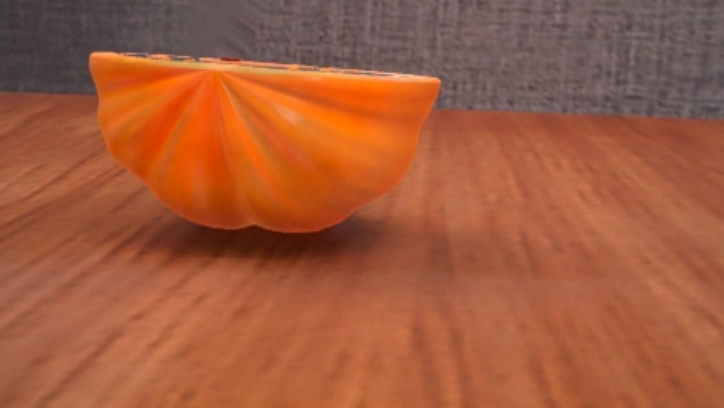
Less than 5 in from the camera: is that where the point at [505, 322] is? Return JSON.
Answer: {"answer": false}
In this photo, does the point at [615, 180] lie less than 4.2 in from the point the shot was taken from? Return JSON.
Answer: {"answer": false}
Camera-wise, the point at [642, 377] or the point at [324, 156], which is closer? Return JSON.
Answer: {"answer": "point at [642, 377]"}
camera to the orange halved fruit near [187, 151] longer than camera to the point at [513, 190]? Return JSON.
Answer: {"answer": false}
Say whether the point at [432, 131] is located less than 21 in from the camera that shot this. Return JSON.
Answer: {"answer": true}
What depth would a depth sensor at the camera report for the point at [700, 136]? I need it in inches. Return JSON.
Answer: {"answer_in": 13.2}
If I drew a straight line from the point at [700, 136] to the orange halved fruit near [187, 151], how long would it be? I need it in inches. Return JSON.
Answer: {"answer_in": 7.9}
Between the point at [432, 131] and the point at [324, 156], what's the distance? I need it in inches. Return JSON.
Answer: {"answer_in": 6.0}
